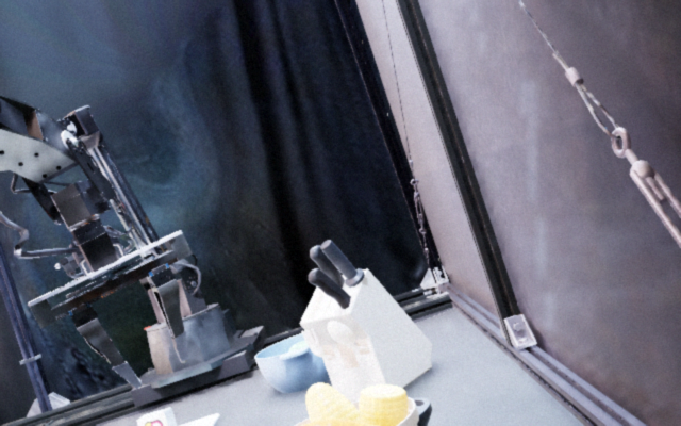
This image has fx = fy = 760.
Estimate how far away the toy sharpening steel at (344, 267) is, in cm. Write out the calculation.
Real span: about 5.7 cm
Edges: (321, 244), (359, 282)
Span in the image = sqrt((359 - 321)^2 + (282 - 244)^2) = 54 px
Depth = focal length * real span / span in the image = 760 * 5.7 / 54 = 80.2 cm
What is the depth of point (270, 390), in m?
1.03
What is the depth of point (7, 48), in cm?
138.3
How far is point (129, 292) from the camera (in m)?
1.41
